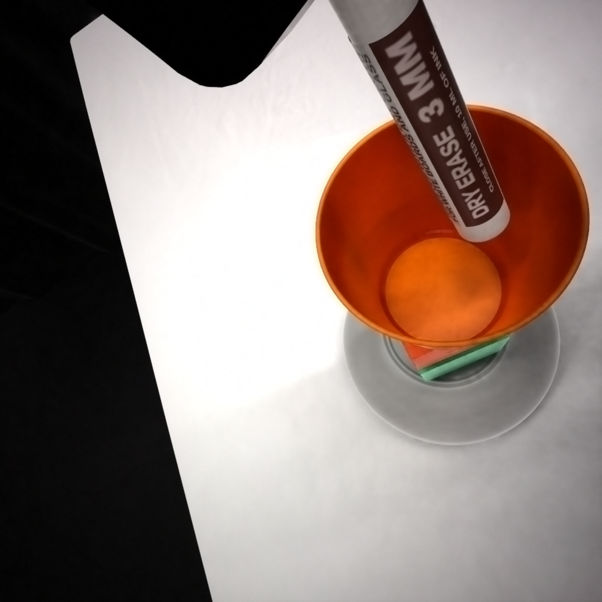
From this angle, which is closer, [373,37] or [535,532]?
[373,37]

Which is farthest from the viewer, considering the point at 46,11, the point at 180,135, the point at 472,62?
the point at 46,11

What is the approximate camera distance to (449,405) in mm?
297

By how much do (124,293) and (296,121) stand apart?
1.157m

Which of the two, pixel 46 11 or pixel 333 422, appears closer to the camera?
pixel 333 422

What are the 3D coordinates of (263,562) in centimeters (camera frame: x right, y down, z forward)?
(-3.3, 22.9, 37.5)

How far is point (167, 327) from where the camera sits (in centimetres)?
46.7

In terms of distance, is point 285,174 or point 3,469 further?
point 3,469

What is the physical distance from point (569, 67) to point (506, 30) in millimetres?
74

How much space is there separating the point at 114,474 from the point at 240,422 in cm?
109.8

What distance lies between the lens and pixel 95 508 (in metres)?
1.290

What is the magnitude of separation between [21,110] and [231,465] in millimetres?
966

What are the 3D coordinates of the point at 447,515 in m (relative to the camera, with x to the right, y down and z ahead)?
(0.115, 0.170, 0.338)

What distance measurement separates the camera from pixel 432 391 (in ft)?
0.982

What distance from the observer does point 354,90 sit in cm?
46.2

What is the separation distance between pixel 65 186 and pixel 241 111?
0.886 meters

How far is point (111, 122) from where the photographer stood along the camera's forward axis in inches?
22.67

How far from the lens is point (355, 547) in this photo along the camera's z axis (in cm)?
35.4

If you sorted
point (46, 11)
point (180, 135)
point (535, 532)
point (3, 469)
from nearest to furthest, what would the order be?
point (535, 532)
point (180, 135)
point (46, 11)
point (3, 469)

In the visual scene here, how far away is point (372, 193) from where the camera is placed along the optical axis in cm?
16.5

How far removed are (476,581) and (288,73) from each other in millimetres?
528

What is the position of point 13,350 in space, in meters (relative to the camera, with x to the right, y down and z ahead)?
(-1.048, 0.179, 1.559)

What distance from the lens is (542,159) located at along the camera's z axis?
0.427 feet
